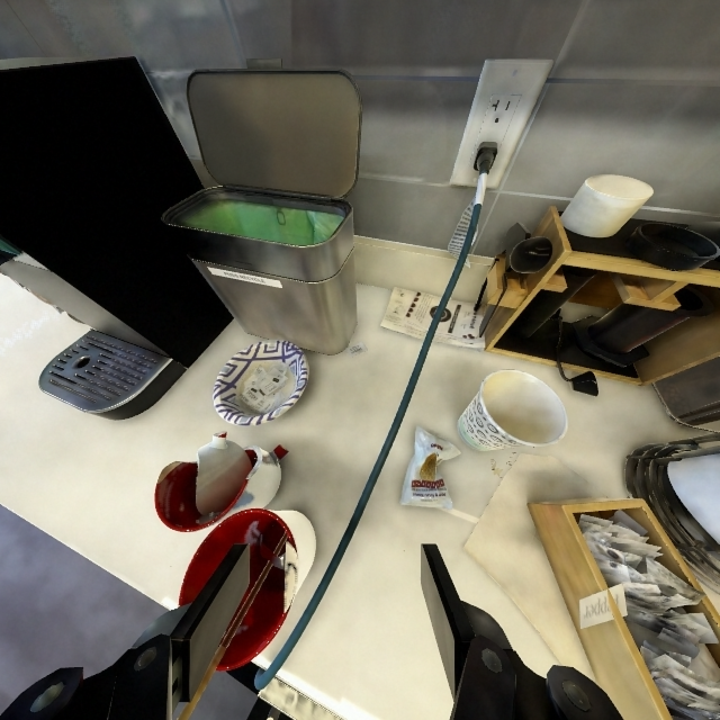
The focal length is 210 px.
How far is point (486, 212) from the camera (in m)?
0.352
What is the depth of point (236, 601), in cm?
9.5
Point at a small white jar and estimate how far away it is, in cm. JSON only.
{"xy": [606, 216], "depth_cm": 24.2}
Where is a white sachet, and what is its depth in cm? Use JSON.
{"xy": [417, 491], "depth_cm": 27.5}
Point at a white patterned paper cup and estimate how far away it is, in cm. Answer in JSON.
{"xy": [501, 404], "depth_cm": 30.6}
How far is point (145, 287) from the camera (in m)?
0.306
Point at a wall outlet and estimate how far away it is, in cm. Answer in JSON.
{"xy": [505, 111], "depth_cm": 26.1}
